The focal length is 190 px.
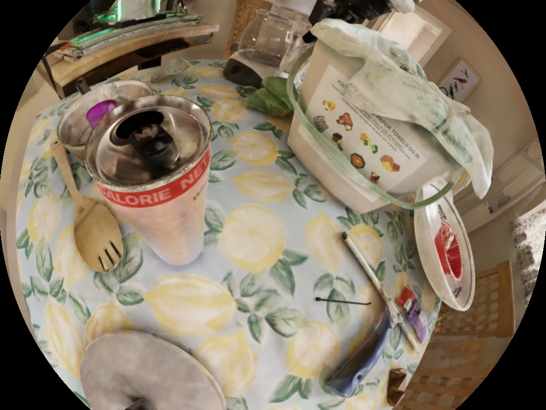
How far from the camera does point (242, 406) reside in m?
0.114

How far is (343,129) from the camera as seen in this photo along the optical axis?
207 millimetres

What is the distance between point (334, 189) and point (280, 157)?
10.1 cm

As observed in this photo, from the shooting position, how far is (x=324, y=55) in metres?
0.173

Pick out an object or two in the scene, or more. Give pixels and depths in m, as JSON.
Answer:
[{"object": "pale green bag", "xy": [390, 88], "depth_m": 0.128}, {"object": "brown zigzag block", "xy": [394, 375], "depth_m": 0.168}, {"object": "orange can", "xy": [160, 184], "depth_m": 0.051}]

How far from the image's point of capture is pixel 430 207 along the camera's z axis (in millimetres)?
390

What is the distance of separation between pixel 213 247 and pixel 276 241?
0.077 metres

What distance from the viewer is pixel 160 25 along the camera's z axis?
33.2 cm

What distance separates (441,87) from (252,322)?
1382 mm

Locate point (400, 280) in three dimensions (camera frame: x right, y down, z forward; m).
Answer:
(0.227, 0.134, 0.266)

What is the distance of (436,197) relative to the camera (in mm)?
180

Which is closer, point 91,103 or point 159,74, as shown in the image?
point 91,103

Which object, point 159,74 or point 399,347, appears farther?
point 159,74

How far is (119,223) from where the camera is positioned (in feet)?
0.541

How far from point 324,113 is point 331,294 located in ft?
0.753

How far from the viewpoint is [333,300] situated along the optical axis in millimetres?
209

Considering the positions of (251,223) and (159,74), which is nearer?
(251,223)

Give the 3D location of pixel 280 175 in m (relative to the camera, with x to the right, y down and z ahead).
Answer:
(0.011, -0.044, 0.278)
